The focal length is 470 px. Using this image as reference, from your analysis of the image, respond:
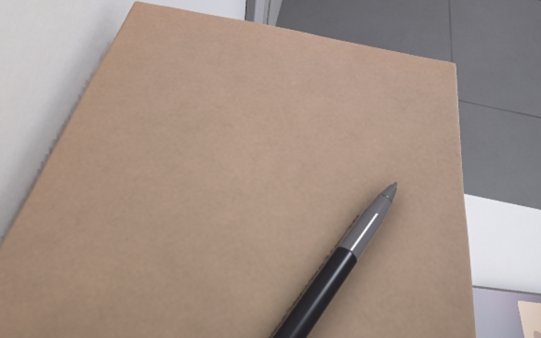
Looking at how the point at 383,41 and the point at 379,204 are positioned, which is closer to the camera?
the point at 379,204

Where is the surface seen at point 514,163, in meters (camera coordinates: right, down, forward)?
(0.679, -0.014, 1.300)

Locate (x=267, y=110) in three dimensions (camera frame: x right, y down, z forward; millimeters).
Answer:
(-2, -28, 222)

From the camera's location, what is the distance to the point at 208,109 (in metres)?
0.219

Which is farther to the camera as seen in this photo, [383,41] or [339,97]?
[383,41]

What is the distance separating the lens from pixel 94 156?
0.654 ft

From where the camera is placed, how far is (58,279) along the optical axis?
0.560ft

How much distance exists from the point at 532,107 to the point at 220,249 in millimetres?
1505

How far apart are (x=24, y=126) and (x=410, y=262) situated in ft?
0.555

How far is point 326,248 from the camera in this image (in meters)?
0.187

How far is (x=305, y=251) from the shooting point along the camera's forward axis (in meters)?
0.186

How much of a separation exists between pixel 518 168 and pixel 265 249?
51.35 inches

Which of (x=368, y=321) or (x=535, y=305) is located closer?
(x=368, y=321)

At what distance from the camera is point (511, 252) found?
0.358 meters

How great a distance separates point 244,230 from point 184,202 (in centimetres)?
2.7

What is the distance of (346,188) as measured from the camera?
20.3 centimetres

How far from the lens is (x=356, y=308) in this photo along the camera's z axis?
175mm

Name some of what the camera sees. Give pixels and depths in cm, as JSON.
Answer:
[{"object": "black pen", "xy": [308, 308], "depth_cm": 16.5}]
